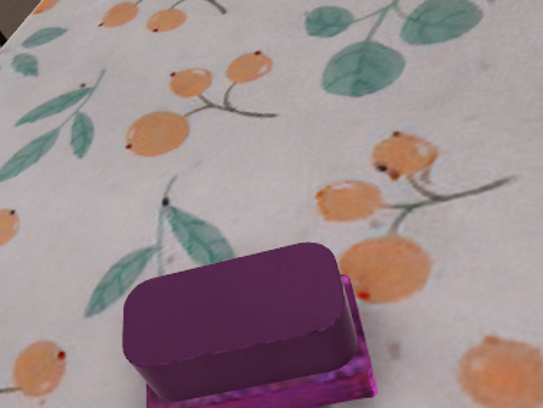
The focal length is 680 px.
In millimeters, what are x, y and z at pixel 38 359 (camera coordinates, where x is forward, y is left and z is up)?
(233, 82, -55)

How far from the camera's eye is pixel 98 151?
0.297m

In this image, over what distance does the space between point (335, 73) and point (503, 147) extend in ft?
0.262

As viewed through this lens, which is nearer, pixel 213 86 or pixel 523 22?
pixel 523 22

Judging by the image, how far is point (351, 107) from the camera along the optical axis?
274 millimetres

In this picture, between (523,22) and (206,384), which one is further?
(523,22)

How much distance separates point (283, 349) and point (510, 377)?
65 mm

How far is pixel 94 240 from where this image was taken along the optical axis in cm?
26.5

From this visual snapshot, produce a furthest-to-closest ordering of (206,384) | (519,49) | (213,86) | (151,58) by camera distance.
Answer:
(151,58) → (213,86) → (519,49) → (206,384)

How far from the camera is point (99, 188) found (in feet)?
0.921

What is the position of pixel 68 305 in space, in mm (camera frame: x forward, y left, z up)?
(247, 76, -38)

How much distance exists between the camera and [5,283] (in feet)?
0.853

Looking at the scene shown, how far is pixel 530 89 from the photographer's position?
0.255 metres

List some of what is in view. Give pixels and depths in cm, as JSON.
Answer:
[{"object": "purple block", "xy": [233, 341], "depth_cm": 17.2}]

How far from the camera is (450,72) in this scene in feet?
0.901

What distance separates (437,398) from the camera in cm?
19.2

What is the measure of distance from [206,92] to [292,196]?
0.265ft

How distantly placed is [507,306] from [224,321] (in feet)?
0.278
